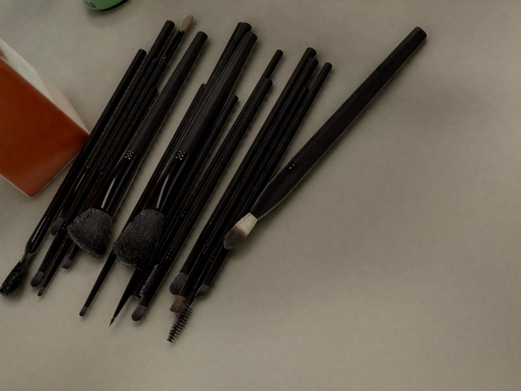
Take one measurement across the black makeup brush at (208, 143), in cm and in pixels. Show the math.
True size ≈ 10.8 cm
Endpoints: (160, 232), (235, 94)
Size in pixels = √((235 - 160)² + (232 - 94)²) = 157 px
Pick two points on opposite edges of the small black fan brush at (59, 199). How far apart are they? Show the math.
True size ≈ 21.1 cm
Endpoints: (4, 295), (146, 52)
Size in pixels = √((146 - 4)² + (295 - 52)²) = 281 px
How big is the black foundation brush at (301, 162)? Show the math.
True size ≈ 17.9 cm
Endpoints: (224, 247), (422, 30)
Size in pixels = √((422 - 224)² + (247 - 30)²) = 294 px
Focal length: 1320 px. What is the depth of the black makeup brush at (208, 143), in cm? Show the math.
Distance = focal length × true size / size in pixels = 1320 × 10.8 / 157 = 90.8 cm
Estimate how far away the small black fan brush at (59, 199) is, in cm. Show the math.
Distance = focal length × true size / size in pixels = 1320 × 21.1 / 281 = 99.1 cm
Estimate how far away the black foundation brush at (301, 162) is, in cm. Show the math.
Distance = focal length × true size / size in pixels = 1320 × 17.9 / 294 = 80.4 cm
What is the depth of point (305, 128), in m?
0.831
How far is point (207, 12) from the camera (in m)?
0.971
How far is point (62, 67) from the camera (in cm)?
105.3
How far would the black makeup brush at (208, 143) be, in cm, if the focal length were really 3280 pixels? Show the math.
Distance = focal length × true size / size in pixels = 3280 × 10.8 / 157 = 225.6 cm
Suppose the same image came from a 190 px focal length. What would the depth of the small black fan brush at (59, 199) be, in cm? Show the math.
Distance = focal length × true size / size in pixels = 190 × 21.1 / 281 = 14.3 cm
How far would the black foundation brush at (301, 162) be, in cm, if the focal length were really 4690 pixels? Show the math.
Distance = focal length × true size / size in pixels = 4690 × 17.9 / 294 = 285.5 cm
